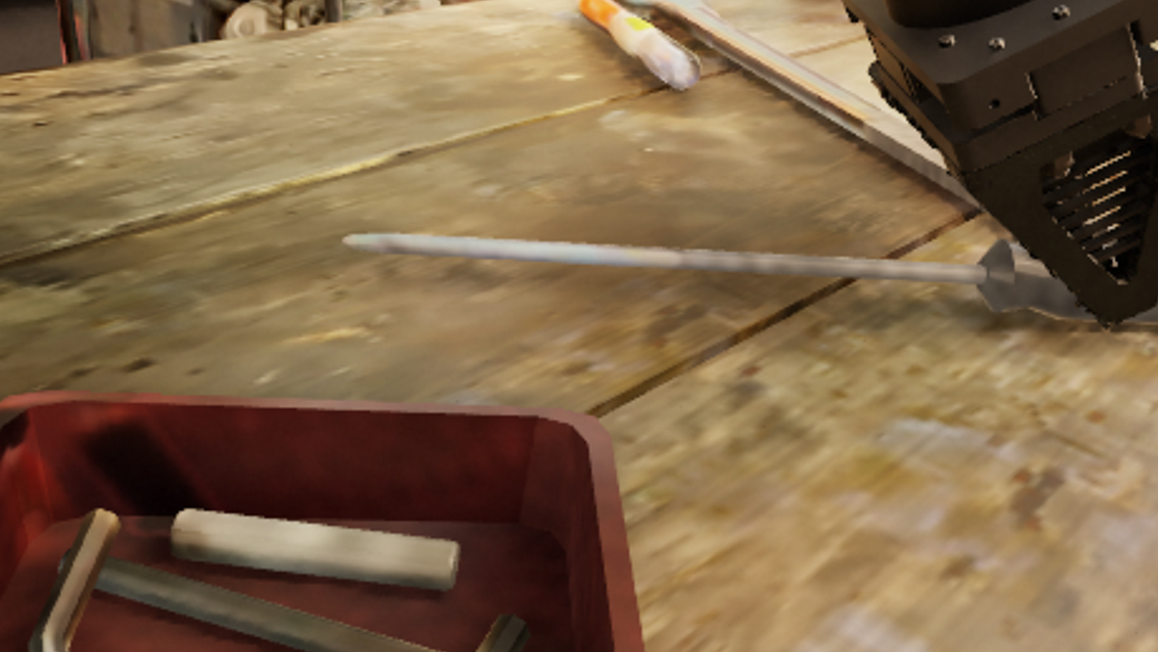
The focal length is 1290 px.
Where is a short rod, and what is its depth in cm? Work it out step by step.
Position in the image: (275, 542)
Opposite edges: (171, 532), (457, 567)
Apparent size = √((457 - 171)² + (567 - 532)²) = 288 px
Real size ≈ 5.1 cm
Depth = focal length · real size / apparent size = 1290 · 5.1 / 288 = 22.8 cm
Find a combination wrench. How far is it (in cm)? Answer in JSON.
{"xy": [680, 13], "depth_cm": 62.1}
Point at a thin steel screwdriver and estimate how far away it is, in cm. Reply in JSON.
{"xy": [1018, 285], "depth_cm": 36.5}
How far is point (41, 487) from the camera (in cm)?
23.2
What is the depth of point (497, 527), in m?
0.252
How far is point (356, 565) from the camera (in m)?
0.228
